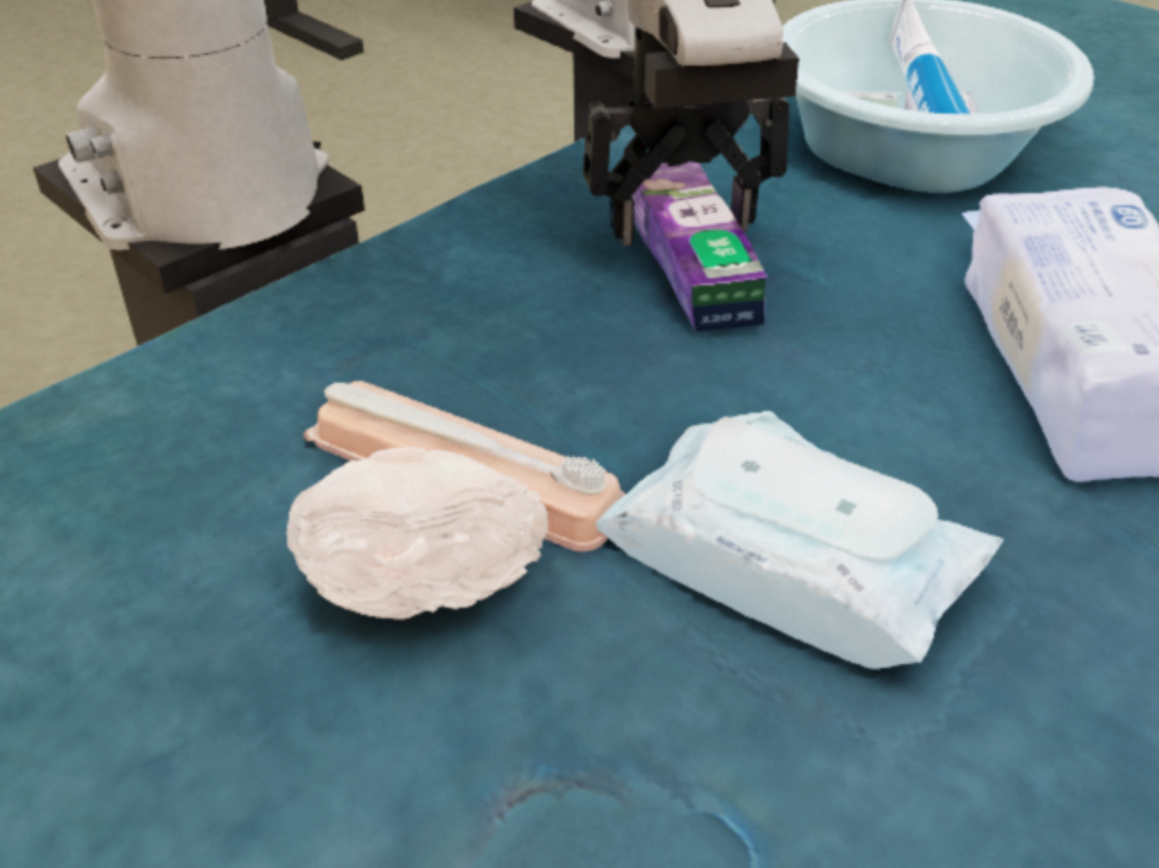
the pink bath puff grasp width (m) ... 0.083
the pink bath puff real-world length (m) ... 0.127
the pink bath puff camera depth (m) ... 0.567
